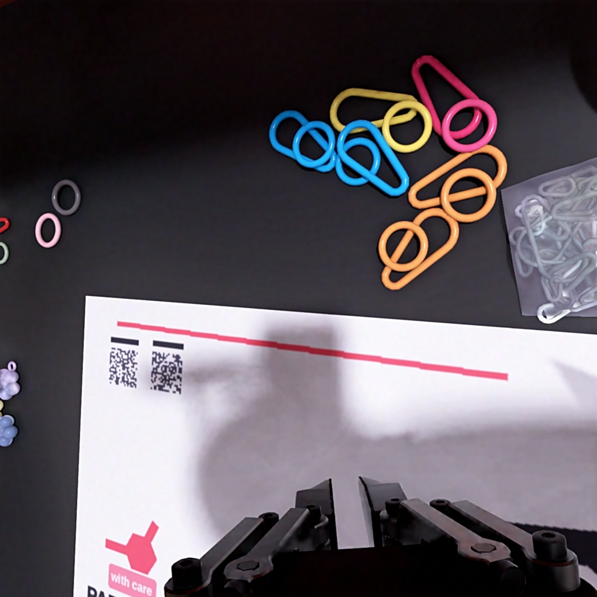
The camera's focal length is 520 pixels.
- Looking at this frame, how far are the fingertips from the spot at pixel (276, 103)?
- 8.0 in
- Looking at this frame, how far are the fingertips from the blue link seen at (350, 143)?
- 6.5 in
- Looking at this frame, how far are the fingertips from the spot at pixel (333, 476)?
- 1.9 in
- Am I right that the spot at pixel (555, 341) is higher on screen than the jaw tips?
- yes
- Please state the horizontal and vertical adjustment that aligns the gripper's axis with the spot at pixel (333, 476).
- left 0.1 in, down 0.4 in
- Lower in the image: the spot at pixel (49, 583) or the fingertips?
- the spot at pixel (49, 583)
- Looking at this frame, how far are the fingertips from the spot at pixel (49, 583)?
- 10.7 in
